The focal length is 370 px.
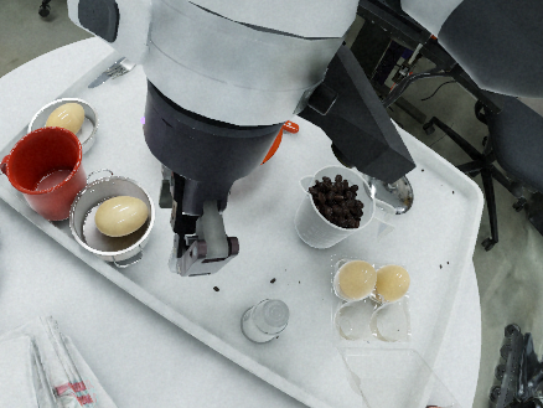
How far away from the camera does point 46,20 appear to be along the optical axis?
154.6 centimetres

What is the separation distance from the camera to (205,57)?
5.10 inches

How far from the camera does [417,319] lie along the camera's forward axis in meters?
0.47

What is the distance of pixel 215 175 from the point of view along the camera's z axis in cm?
19.3

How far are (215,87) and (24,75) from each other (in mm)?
553

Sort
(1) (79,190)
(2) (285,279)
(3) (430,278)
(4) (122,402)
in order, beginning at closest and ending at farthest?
1. (4) (122,402)
2. (1) (79,190)
3. (2) (285,279)
4. (3) (430,278)

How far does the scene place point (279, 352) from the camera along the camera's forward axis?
40.1 cm

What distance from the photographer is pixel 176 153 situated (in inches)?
7.16

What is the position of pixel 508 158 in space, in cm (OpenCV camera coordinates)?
(85.9, -18.6, 116.8)

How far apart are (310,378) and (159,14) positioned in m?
0.39

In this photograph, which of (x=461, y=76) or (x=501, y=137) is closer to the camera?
(x=461, y=76)

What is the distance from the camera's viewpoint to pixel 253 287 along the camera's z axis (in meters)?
0.43

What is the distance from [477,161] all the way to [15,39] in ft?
7.54

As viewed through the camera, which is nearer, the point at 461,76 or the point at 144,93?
the point at 144,93

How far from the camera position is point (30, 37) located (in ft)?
4.82

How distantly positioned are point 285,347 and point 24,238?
1.130ft

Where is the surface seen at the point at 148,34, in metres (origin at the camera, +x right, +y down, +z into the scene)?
(-0.048, -0.070, 0.136)
